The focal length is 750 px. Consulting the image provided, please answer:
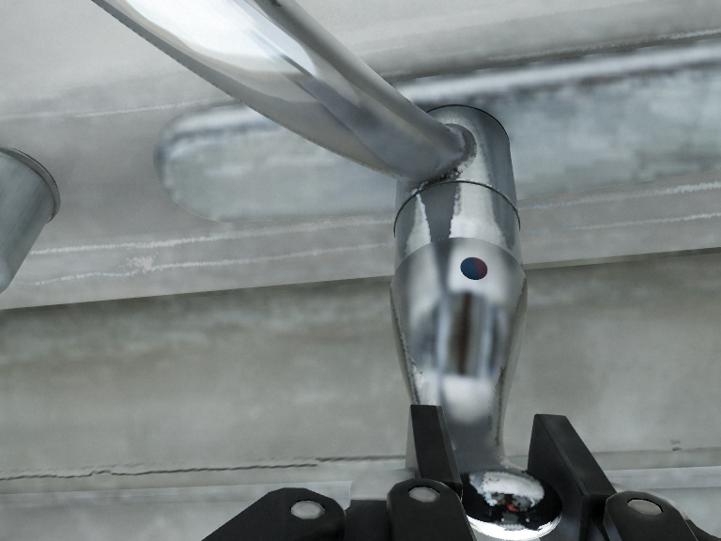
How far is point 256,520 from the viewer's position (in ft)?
0.36

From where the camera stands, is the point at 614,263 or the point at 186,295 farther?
the point at 186,295

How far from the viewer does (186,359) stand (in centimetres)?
40.2

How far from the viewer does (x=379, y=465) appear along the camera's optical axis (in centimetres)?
33.7

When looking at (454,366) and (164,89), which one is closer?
(454,366)

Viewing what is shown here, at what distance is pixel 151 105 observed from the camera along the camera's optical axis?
1.018 ft

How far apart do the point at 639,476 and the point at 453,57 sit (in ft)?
0.64

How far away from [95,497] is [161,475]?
4.4 centimetres

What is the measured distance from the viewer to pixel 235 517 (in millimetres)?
109

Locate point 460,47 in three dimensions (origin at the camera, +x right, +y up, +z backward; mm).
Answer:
(38, 84, -285)

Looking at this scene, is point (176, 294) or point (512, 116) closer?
point (512, 116)

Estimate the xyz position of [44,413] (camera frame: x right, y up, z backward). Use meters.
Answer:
(-0.165, -0.075, -0.394)

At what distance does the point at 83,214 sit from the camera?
1.168 ft

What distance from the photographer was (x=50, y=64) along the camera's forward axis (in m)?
0.33

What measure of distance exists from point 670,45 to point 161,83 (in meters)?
0.20

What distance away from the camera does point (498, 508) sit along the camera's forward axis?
0.13 m

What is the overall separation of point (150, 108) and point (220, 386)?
14.6 cm

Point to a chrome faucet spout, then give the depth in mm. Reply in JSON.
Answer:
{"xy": [354, 113], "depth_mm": 190}
